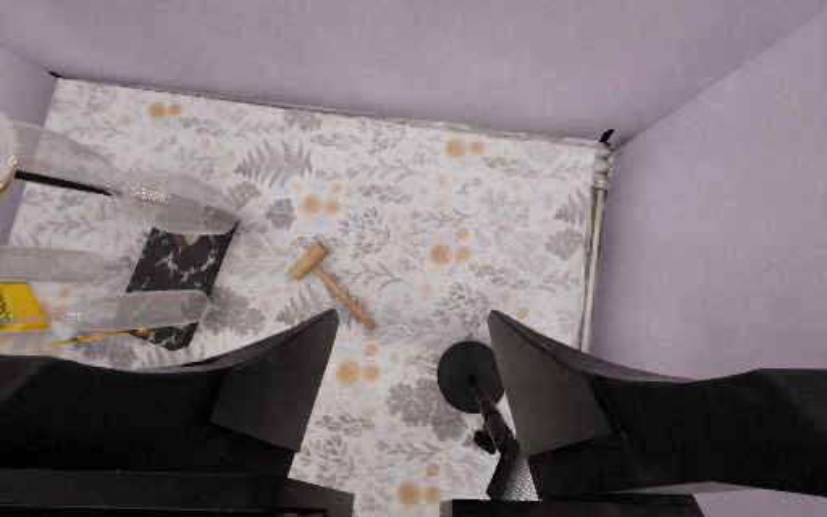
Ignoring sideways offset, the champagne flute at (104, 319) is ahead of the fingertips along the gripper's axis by 6.1 centimeters.
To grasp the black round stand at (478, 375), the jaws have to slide right.
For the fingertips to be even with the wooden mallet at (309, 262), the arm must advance 21.7 centimeters.
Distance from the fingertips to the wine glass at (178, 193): 32.3 centimeters.
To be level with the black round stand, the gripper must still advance 7.2 centimeters.
